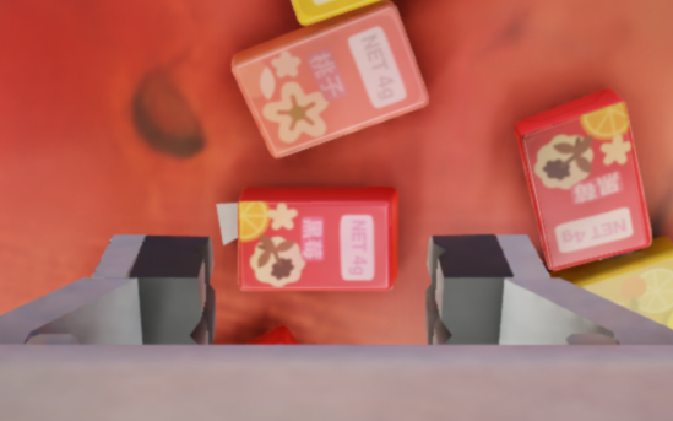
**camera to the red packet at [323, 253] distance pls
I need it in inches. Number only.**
5.8

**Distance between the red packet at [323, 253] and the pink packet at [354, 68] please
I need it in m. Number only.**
0.031

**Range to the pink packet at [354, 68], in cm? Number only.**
13.7

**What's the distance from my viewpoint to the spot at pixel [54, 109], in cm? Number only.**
14.6

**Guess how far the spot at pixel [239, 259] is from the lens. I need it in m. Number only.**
0.149

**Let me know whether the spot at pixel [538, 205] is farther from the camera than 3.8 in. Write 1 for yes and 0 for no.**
1

